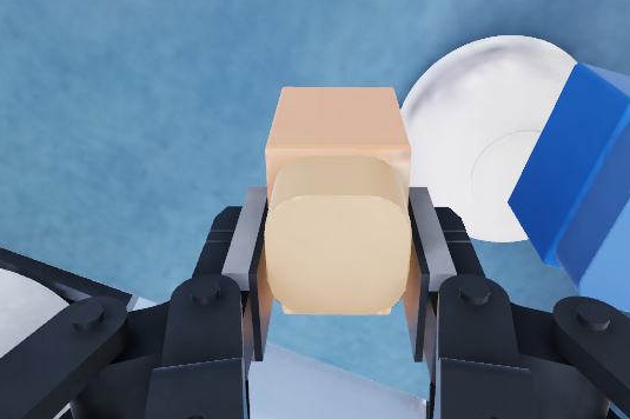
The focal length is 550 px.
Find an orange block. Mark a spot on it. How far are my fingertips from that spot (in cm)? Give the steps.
Where the fingertips would meet: at (337, 232), depth ≈ 13.5 cm
Orange block: at (350, 185), depth ≈ 10.3 cm
Forward = object depth - fingertip depth = 10.3 - 13.5 = -3.2 cm
Right of the fingertips ≈ 0.2 cm
Down from the fingertips ≈ -1.4 cm
Distance = sqrt(forward^2 + right^2 + down^2) = sqrt((-3.2)^2 + 0.2^2 + (-1.4)^2) = 3.5 cm
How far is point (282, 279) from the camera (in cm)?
10.7
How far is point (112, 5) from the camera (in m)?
0.298
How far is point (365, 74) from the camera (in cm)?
31.0
